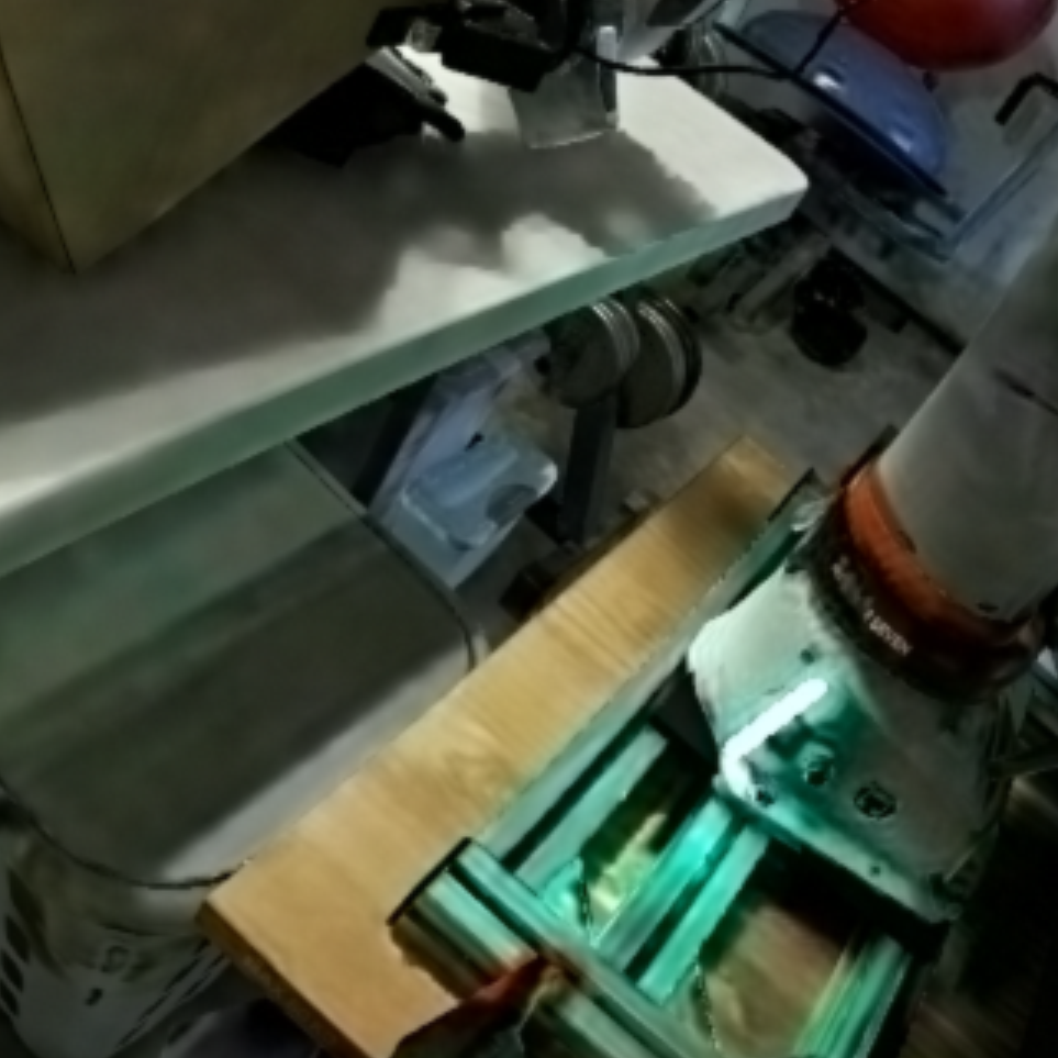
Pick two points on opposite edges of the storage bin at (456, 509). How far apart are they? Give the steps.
True size: about 13.3 cm
Edge pixels: (440, 464), (507, 531)
Size in pixels = sqrt((507 - 440)^2 + (531 - 464)^2) = 95 px
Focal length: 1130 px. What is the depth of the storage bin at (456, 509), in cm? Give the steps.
Distance = focal length * true size / size in pixels = 1130 * 13.3 / 95 = 158.2 cm
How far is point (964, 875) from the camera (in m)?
0.57
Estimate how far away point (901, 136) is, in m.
2.12
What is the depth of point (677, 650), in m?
0.63
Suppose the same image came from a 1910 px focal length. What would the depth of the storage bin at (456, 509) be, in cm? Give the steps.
Distance = focal length * true size / size in pixels = 1910 * 13.3 / 95 = 267.4 cm
